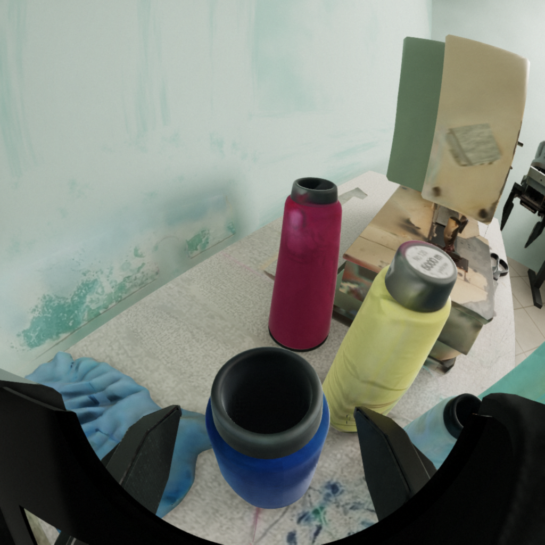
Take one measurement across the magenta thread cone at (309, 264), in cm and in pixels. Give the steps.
True size ≈ 5.4 cm
Edges: (277, 260), (337, 269)
Apparent size = sqrt((337 - 277)^2 + (269 - 260)^2) = 61 px
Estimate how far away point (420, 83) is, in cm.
17.5
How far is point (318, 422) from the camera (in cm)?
7.2
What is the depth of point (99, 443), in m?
0.168
